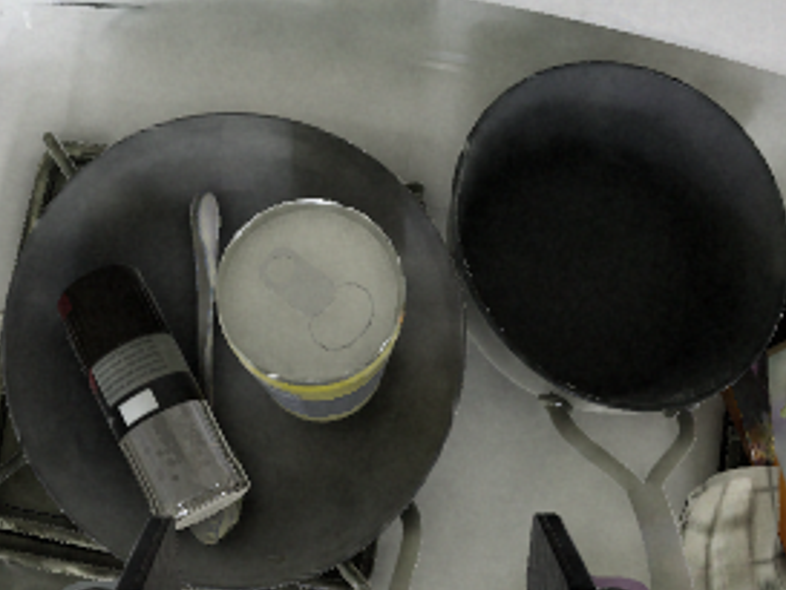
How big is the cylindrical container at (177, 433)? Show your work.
Physical size ≈ 10.5 cm
Opposite edges: (97, 296), (209, 514)
Apparent size = √((209 - 97)² + (514 - 296)²) = 245 px
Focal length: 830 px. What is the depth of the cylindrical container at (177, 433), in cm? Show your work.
Distance = focal length × physical size / apparent size = 830 × 10.5 / 245 = 35.6 cm
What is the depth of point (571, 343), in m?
0.422
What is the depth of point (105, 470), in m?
0.370
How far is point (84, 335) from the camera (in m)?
0.341
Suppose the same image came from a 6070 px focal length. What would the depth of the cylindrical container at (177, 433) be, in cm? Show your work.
Distance = focal length × physical size / apparent size = 6070 × 10.5 / 245 = 260.1 cm
